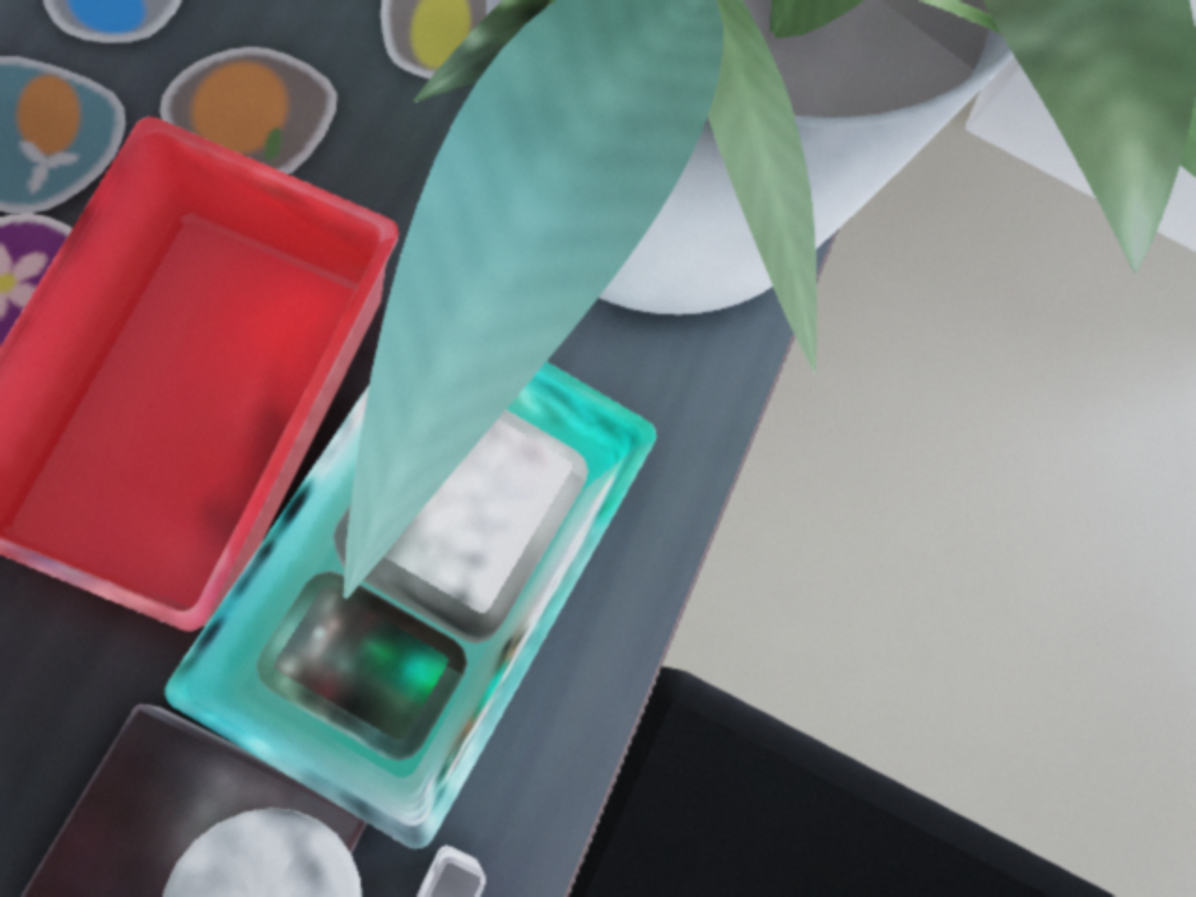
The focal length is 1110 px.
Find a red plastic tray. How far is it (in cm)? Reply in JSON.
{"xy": [178, 247], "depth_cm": 41.1}
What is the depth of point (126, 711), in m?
0.370
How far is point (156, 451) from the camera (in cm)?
39.1
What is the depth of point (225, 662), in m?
0.346
